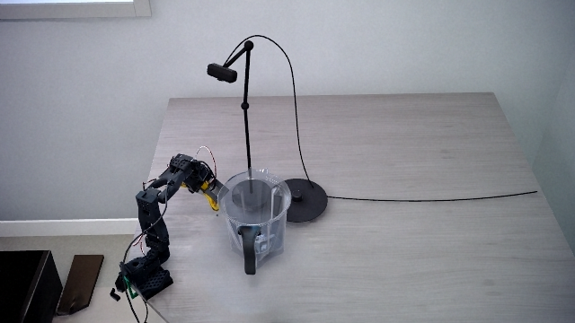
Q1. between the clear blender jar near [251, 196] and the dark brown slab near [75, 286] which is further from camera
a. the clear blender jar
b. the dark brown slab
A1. b

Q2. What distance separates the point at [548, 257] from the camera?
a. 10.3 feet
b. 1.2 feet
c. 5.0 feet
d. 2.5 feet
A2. c

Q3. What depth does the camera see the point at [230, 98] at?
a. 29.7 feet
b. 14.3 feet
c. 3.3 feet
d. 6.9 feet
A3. d

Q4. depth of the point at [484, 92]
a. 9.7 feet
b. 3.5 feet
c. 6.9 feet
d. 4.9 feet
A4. c

